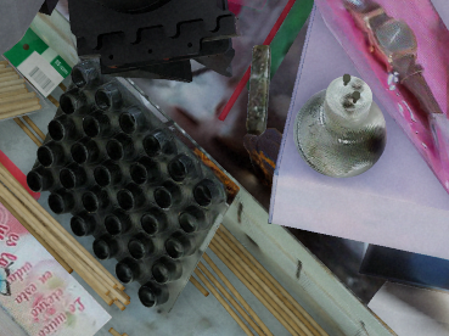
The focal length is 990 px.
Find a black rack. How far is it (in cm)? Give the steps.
Pixel: (178, 200)
Endpoints: (54, 117), (201, 256)
Size in the image = √((201 - 54)² + (256 - 117)²) = 202 px
Real size ≈ 12.8 cm
Distance = focal length · real size / size in the image = 990 · 12.8 / 202 = 62.7 cm
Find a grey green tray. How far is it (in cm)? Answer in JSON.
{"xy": [292, 274], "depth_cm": 61.1}
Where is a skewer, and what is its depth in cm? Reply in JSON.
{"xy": [302, 309], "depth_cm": 62.8}
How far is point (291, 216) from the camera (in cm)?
53.5
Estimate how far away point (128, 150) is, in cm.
59.9
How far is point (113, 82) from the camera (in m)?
0.600
